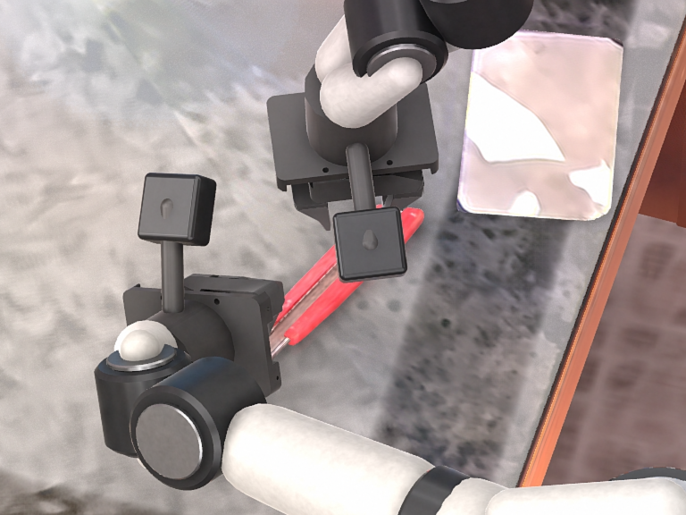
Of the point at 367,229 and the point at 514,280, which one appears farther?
the point at 514,280

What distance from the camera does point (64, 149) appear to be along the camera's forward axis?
7.278 ft

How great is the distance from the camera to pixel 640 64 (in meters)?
2.234

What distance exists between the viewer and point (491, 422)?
6.847ft

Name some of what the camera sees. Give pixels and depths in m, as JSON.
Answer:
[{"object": "flat rectangular card", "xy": [545, 159], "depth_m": 2.193}]

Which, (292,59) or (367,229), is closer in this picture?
(367,229)

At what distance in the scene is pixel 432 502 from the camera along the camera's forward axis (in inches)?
70.57

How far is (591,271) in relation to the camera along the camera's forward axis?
2145mm

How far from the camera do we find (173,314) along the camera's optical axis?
6.573 ft

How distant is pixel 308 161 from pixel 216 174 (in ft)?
0.578

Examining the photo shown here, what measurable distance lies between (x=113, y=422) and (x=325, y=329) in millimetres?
247

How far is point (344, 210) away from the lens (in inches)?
85.85

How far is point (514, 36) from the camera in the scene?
7.382ft

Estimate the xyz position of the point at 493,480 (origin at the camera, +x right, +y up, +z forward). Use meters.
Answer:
(0.095, -0.140, 2.064)

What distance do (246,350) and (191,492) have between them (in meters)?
0.112

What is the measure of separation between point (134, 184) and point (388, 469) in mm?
453

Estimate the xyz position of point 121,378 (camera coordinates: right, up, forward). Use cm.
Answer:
(-12.9, -7.1, 191.0)

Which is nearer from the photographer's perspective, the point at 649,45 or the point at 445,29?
the point at 445,29
